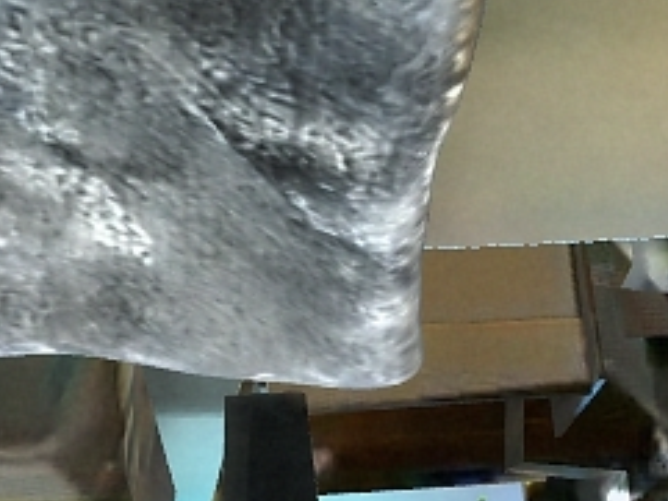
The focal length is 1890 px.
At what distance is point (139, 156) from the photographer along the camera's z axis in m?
0.260

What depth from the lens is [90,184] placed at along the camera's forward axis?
267 millimetres

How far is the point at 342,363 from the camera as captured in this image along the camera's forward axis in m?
0.292

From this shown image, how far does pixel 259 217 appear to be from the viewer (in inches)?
10.42

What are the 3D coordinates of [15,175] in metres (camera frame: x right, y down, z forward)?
(-0.045, -0.011, 0.267)

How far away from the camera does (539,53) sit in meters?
0.275

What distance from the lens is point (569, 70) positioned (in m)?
0.279

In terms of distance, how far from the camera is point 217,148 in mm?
253

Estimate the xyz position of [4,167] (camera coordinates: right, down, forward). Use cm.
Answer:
(-4.7, -1.2, 26.5)

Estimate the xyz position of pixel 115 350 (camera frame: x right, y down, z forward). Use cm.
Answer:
(-3.5, 1.6, 30.0)

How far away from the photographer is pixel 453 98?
238mm

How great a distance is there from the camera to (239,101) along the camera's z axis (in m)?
0.241
